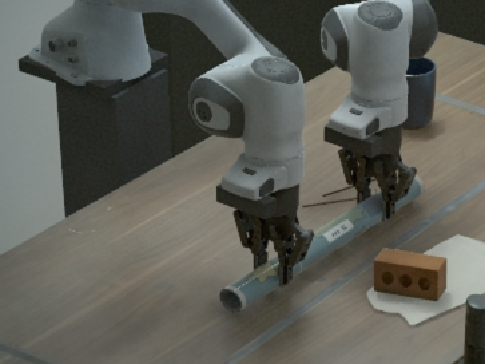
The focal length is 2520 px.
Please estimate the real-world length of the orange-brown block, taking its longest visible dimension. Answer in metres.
0.1
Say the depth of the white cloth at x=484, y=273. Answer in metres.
3.8
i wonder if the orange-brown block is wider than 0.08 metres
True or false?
False.
